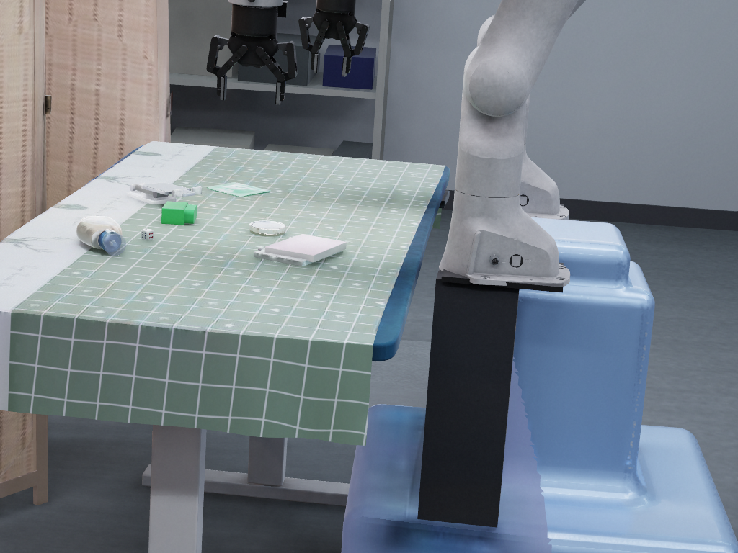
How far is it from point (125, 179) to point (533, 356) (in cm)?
95.1

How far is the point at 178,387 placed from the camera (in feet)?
8.01

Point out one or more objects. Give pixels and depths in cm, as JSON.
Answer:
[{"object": "white bottle", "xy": [98, 231], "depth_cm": 280.8}, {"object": "pale rectangular slab", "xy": [297, 253], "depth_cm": 282.6}, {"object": "green toy block", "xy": [174, 217], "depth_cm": 304.0}, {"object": "green packet", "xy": [225, 188], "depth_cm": 335.8}]

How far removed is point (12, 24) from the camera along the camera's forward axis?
129.85 inches

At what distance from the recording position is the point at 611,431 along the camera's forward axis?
3033 millimetres

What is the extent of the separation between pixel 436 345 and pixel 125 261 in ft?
1.78

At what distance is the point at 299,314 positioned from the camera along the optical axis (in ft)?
8.30

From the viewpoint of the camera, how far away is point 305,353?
2414mm

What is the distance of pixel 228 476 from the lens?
3793mm

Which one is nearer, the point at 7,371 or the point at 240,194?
the point at 7,371

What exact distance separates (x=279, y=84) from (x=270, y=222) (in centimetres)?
38.2

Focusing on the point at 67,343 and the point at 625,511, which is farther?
the point at 625,511

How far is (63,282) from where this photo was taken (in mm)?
2618

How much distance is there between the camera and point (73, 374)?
2.46 metres

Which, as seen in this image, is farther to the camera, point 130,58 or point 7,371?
point 130,58

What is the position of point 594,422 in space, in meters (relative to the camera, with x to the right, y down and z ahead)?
(0.410, 0.266, 3.030)

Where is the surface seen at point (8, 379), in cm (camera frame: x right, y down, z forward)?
(-53.5, 15.2, 246.6)

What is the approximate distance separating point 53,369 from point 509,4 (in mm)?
937
